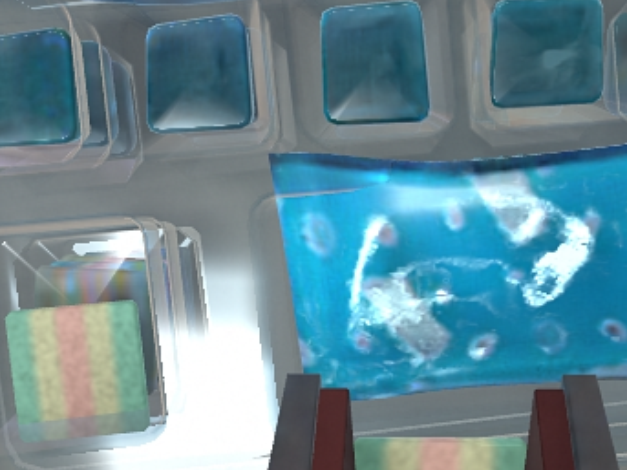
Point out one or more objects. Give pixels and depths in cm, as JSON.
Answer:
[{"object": "blue packet", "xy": [558, 280], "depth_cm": 14.4}]

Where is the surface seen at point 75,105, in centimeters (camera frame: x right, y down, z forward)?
(-3.6, -2.0, 15.2)

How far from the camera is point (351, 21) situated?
0.146m

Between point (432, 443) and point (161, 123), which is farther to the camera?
point (161, 123)

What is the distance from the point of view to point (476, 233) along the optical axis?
141mm

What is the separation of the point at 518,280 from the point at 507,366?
17mm

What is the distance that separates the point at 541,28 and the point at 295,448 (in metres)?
0.082

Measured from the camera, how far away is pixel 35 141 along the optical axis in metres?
0.153

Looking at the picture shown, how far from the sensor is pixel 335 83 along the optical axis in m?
0.147

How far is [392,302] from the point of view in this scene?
0.147 meters

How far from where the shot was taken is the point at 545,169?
0.137 metres

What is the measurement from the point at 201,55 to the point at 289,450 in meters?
0.075

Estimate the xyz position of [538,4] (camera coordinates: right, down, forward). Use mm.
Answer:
(34, -35, 144)

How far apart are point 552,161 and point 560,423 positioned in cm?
5.3

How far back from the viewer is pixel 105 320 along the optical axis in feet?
0.521

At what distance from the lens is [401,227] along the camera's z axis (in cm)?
14.2
